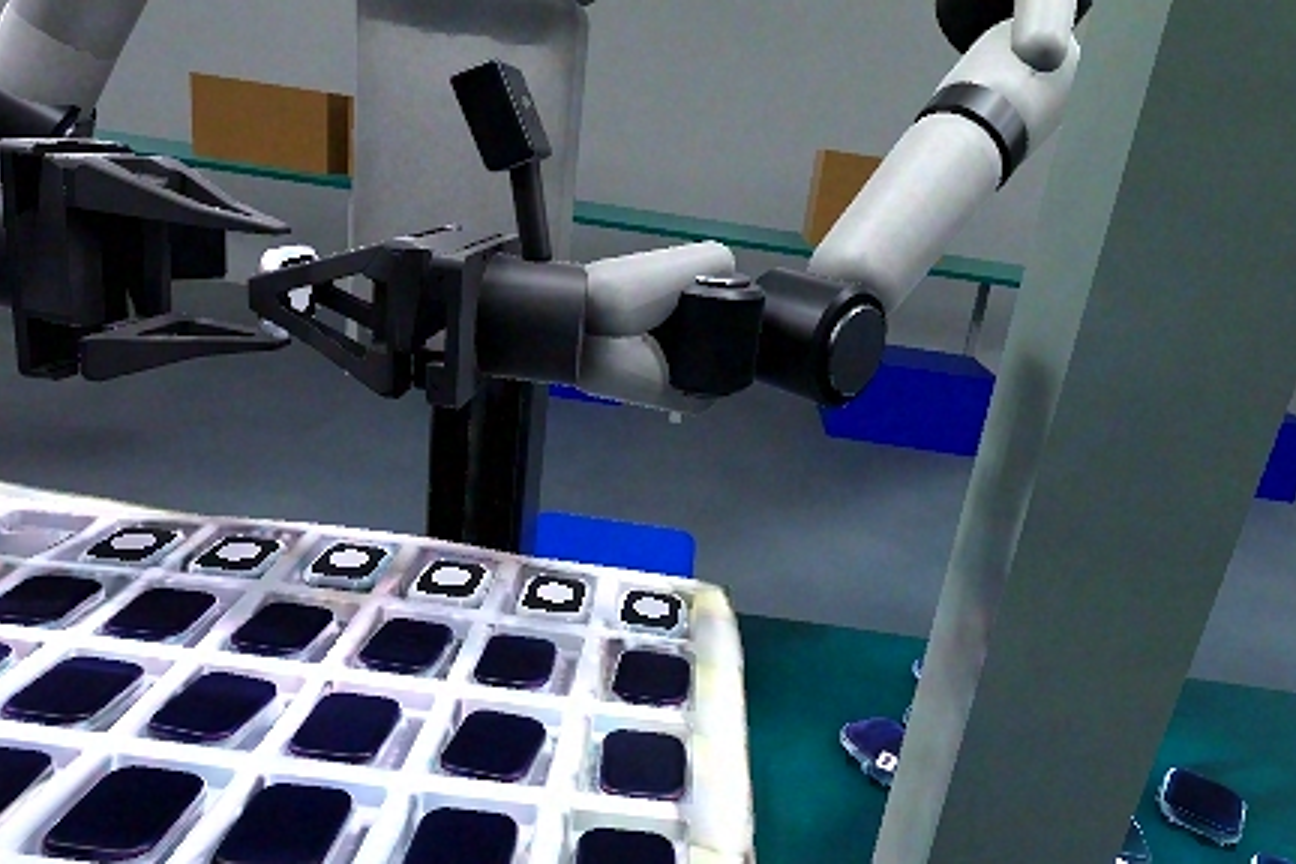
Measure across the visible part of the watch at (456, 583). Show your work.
Real size ≈ 3.6 cm
Endpoints: (417, 578), (485, 588)
Size in pixels = √((485 - 417)² + (588 - 578)²) = 69 px
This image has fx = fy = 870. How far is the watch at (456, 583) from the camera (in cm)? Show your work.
Depth = focal length · real size / size in pixels = 870 · 3.6 / 69 = 45.4 cm
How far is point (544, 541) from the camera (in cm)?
133.0
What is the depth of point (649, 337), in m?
0.414
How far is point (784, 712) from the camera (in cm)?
49.8
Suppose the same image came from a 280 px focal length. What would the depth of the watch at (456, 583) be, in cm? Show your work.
Depth = focal length · real size / size in pixels = 280 · 3.6 / 69 = 14.6 cm
